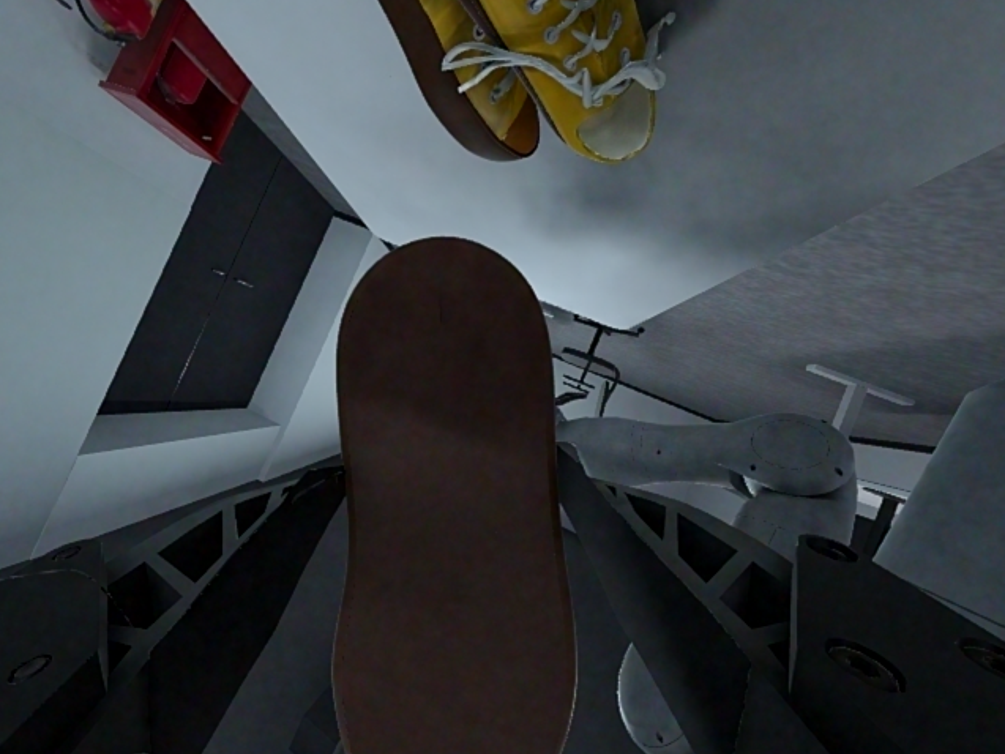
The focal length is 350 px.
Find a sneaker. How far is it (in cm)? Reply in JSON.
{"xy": [493, 669], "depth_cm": 12.0}
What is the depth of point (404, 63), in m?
0.349
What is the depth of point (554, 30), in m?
0.182
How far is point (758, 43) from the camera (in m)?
0.217
